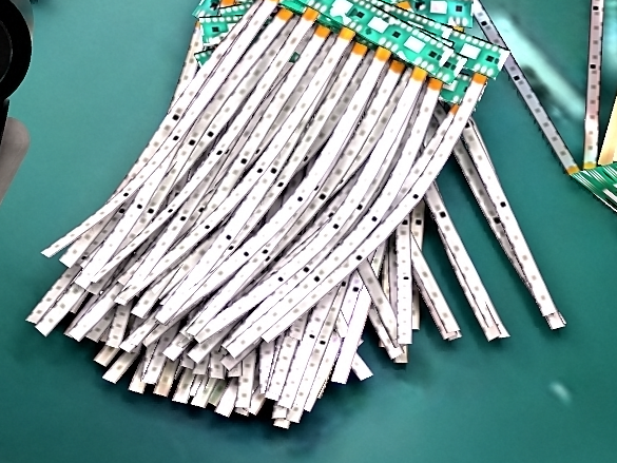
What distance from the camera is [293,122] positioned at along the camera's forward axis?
1836mm

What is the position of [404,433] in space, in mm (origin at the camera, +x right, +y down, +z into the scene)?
(56, 118, 1777)

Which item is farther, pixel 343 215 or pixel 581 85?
pixel 581 85

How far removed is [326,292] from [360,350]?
0.05m

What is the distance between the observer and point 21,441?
69.08 inches

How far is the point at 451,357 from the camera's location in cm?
181.3

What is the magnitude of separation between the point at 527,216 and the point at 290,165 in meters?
0.16

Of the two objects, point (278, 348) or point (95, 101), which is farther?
point (95, 101)

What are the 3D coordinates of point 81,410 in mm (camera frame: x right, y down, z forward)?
(-132, 104, 1770)

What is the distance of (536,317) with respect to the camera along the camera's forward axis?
6.019 feet

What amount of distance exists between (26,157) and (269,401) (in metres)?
0.23

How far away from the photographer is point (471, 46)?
6.188ft

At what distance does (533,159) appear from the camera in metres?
1.91

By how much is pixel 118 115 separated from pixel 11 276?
5.58 inches

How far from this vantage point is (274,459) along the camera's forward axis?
1760 millimetres

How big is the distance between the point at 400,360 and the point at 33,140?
0.28 metres

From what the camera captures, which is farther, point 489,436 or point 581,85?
point 581,85

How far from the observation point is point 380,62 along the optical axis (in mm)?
1861

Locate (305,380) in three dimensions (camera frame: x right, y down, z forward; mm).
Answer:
(-2, 87, 1773)

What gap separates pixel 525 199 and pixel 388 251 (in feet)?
0.34

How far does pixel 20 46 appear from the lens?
145.5 centimetres
